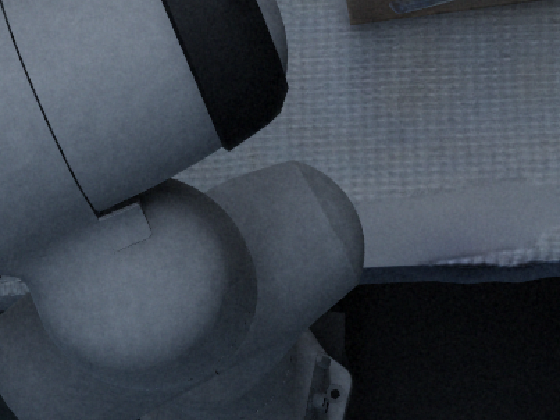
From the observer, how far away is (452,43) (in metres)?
1.37

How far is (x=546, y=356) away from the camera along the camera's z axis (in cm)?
185.6

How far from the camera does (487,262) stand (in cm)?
131.5

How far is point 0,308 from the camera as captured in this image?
1.41m

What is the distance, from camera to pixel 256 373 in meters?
1.04

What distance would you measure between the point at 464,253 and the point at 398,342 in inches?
22.65

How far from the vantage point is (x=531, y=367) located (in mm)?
1854

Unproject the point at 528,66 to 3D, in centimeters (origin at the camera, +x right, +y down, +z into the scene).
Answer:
(22.8, -13.2, 135.9)

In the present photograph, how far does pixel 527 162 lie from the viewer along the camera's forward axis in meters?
1.33

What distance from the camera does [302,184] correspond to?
0.95 metres

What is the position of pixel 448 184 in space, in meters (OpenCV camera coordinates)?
(0.151, -0.023, 1.337)

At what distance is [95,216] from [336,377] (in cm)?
64.5

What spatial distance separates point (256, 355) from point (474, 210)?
1.347 feet

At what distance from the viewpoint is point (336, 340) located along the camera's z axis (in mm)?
1295

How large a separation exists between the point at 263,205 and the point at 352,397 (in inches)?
30.82

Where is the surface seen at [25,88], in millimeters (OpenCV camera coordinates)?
(-105, -50, 620)

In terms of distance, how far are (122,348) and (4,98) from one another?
0.443 ft

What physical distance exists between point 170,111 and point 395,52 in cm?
76.5
